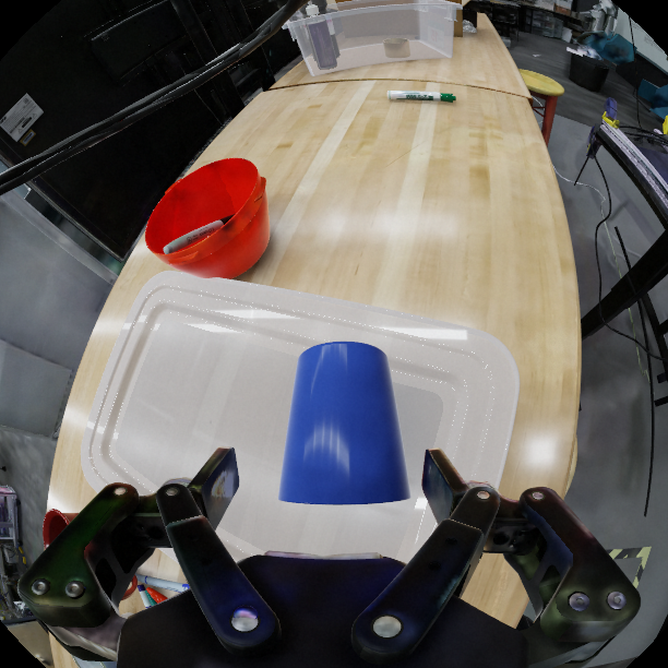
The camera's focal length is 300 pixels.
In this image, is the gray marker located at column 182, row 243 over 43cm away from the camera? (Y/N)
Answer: N
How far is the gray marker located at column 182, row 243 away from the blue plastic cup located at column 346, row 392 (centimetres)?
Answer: 20.3cm
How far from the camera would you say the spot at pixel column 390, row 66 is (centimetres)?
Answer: 49.6cm
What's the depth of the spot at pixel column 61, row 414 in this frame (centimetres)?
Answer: 119.1cm
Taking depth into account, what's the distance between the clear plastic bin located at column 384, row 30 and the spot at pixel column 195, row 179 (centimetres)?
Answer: 57.7cm
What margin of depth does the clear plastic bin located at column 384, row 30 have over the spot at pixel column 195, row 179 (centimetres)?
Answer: 12.1cm
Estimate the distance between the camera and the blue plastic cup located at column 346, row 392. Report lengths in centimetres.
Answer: 16.3cm
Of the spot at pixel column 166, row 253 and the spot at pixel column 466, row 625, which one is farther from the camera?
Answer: The spot at pixel column 166, row 253
